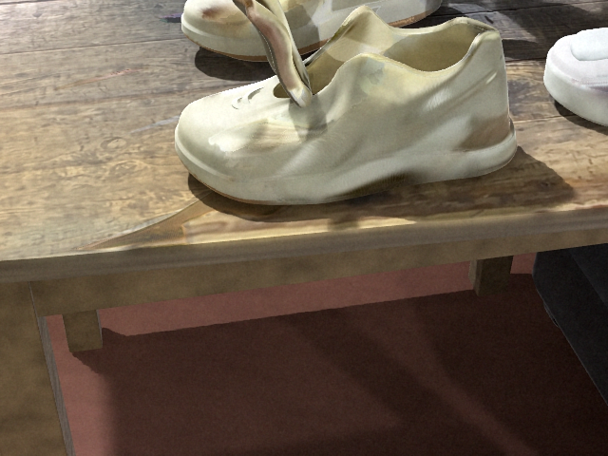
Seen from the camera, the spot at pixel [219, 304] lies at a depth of 1.96 metres.
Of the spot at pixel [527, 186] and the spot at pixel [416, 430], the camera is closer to the spot at pixel [527, 186].
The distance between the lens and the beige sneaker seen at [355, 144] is 0.79 metres.
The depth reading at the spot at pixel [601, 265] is 1.66 metres.
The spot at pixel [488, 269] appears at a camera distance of 1.94 metres.
